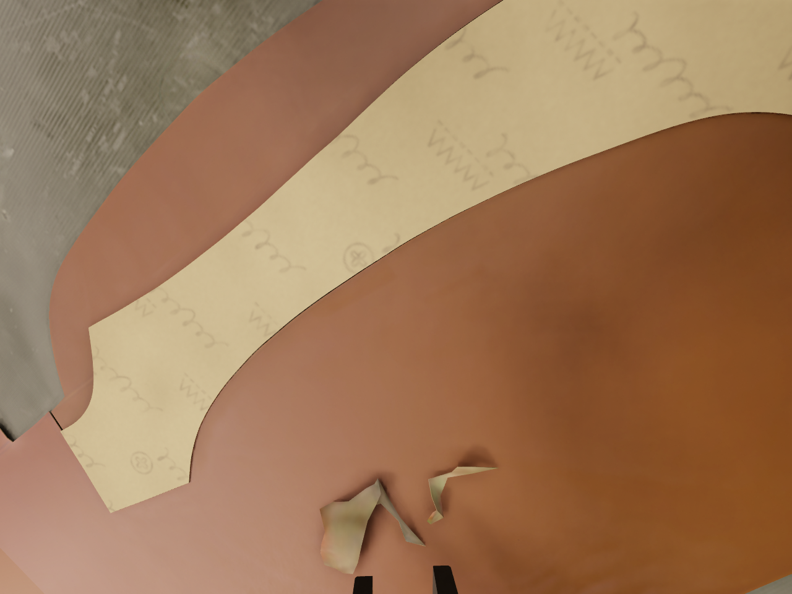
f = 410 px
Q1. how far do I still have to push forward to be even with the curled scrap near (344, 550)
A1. about 8.0 cm

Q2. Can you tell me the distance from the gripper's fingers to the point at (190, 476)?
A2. about 17.5 cm

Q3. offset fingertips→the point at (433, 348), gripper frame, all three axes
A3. right: 1.9 cm; up: 8.8 cm; forward: 6.1 cm

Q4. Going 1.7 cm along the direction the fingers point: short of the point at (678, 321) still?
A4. yes

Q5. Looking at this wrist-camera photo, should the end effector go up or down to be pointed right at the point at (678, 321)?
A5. up

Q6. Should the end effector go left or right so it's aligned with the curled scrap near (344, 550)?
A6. left

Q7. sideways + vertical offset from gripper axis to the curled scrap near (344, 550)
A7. left: 3.2 cm; down: 4.1 cm

